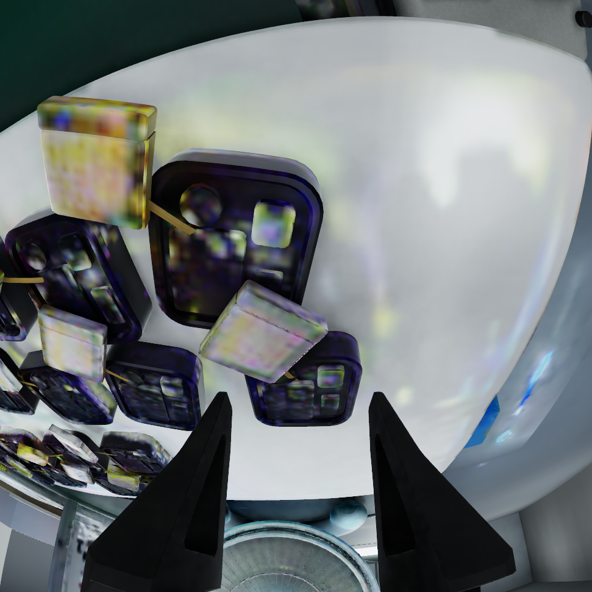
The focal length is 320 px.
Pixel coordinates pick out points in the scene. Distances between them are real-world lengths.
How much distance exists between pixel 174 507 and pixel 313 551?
276 mm

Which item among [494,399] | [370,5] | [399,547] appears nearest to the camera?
[399,547]

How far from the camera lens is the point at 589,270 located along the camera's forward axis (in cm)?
96.8

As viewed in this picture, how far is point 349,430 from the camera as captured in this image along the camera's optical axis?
0.521ft

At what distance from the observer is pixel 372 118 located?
0.064 metres

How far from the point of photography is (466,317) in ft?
0.342

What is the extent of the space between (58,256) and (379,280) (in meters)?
0.097

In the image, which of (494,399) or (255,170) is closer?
(255,170)

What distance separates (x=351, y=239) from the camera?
8.5cm

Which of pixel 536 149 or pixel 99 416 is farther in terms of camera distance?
pixel 99 416

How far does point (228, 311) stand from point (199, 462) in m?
0.045

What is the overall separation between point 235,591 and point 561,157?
1.267 feet

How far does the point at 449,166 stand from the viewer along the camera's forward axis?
0.070 m

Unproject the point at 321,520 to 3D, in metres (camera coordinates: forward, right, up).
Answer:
(0.360, 0.034, -0.306)

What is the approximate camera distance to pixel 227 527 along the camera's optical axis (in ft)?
1.008

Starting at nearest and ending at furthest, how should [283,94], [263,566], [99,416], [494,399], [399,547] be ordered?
1. [283,94]
2. [399,547]
3. [99,416]
4. [263,566]
5. [494,399]

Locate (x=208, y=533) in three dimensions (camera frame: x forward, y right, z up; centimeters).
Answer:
(9.0, -3.2, -8.5)

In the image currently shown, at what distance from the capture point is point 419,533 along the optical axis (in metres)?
0.060

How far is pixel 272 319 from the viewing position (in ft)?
0.253

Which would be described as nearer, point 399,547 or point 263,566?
point 399,547

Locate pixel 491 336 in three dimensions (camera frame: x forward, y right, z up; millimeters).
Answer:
(111, 78, -16)

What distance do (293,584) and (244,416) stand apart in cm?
23.4

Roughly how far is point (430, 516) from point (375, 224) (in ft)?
0.250
